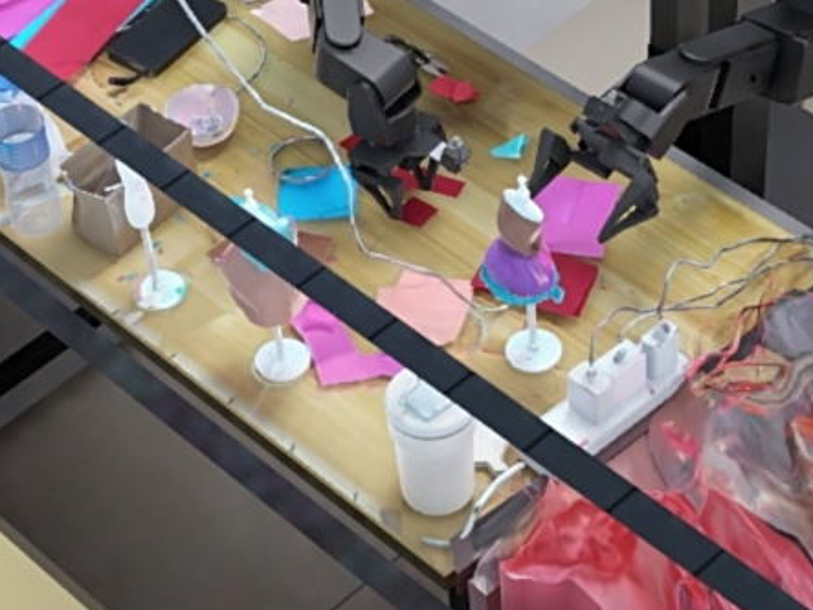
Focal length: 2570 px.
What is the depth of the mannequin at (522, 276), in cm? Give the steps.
Real size ~ 7.8 cm
Edges: (486, 285), (555, 268)
Size in pixels = sqrt((555 - 486)**2 + (285 - 268)**2) = 71 px
Distance from the camera = focal length * real size / size in pixels = 2570 * 7.8 / 71 = 282.3 cm
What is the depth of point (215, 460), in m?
2.877
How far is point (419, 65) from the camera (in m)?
3.190
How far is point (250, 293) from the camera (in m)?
2.764
